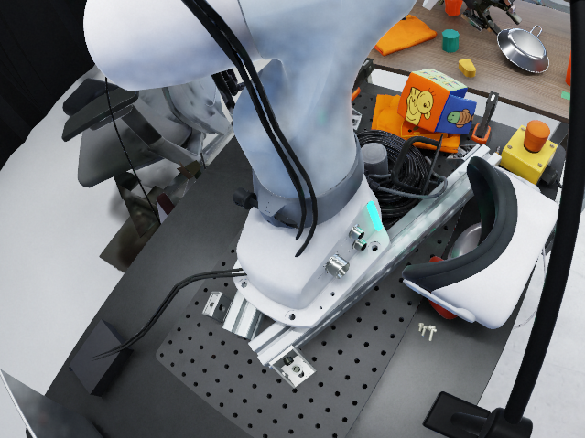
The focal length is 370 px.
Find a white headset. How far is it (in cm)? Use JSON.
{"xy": [492, 272], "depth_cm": 36.5}
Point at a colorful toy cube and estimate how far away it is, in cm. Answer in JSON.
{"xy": [431, 101], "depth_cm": 56.4}
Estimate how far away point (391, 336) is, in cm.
46.6
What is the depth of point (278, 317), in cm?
43.0
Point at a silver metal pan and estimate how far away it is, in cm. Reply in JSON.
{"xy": [511, 44], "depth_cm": 70.3}
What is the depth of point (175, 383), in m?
0.470
